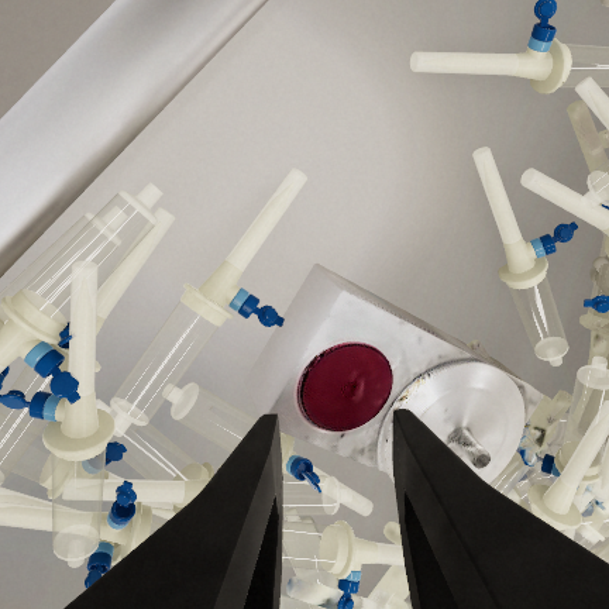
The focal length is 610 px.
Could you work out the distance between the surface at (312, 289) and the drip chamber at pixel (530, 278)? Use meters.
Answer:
Close to 0.081 meters.
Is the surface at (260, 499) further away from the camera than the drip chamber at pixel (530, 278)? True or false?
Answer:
false
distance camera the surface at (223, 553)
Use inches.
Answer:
2.6 inches or so.
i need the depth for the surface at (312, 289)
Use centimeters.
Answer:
Around 20.0 centimeters.
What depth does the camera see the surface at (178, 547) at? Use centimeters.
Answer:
The surface at (178, 547) sits about 6.8 centimeters away.
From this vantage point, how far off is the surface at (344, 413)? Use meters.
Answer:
Looks like 0.195 meters.
